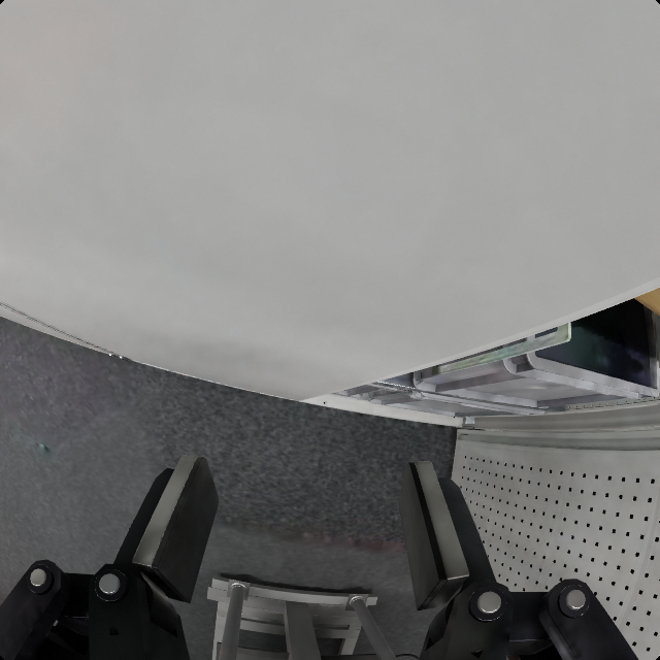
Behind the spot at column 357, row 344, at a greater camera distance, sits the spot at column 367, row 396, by 901 mm.
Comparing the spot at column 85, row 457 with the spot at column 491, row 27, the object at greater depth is the spot at column 85, row 457.
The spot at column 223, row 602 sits 798 mm from the camera.
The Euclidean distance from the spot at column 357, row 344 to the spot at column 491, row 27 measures 142 mm.
